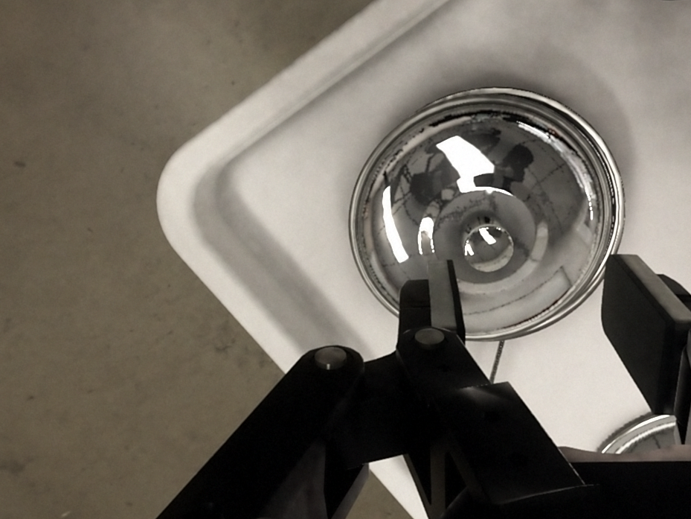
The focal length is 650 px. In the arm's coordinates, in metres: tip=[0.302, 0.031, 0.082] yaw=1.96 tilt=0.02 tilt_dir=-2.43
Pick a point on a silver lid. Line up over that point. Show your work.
Silver lid: at (499, 153)
Spot straight below the gripper: (498, 228)
Offset right in the image ≈ 0.001 m
Offset up in the image ≈ 0.021 m
Image right, in the arm's axes = (cos(yaw), sin(yaw)) = (cos(1.96), sin(1.96)) = (-0.379, 0.925)
Image up, in the arm's axes = (-sin(yaw), cos(yaw)) = (-0.925, -0.379)
Move = offset right × image right + offset up × image up = 0.001 × (-0.379, 0.925) + 0.021 × (-0.925, -0.379) = (-0.020, -0.007) m
Goal = tip + move = (0.302, 0.031) + (-0.020, -0.007) = (0.282, 0.024) m
Length of the move = √((-0.020)² + (-0.007)²) = 0.021 m
Already lined up (within 0.02 m)? 0.021 ≥ 0.02, so no
